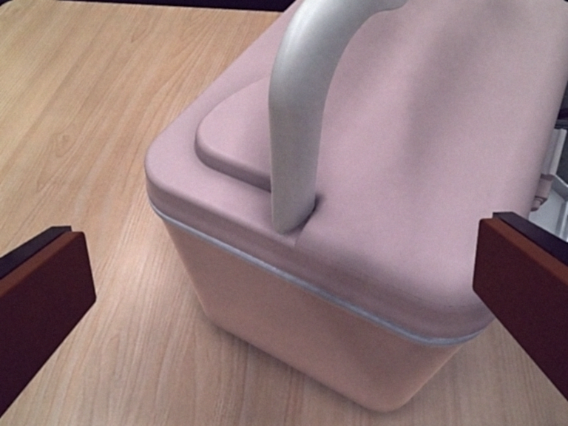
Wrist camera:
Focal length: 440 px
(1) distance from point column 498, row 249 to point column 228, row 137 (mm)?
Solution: 127
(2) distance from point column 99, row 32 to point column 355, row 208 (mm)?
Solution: 471
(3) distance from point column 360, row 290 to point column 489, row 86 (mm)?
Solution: 111
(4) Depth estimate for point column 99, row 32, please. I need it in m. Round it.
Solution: 0.51
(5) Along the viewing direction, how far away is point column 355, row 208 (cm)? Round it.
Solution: 16
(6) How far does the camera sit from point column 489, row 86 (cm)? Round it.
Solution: 19
